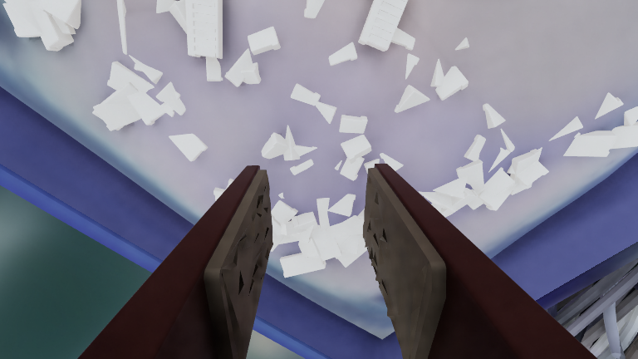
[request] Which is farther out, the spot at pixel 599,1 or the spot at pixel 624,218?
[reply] spot at pixel 624,218
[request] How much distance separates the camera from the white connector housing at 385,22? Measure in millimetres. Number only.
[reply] 79
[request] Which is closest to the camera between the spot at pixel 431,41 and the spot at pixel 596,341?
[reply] spot at pixel 431,41
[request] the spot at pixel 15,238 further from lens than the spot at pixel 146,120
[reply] yes
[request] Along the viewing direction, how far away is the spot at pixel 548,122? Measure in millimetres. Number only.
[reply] 95
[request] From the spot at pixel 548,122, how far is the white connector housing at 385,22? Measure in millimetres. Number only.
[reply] 72
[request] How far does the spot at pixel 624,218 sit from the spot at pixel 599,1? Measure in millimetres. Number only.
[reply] 113
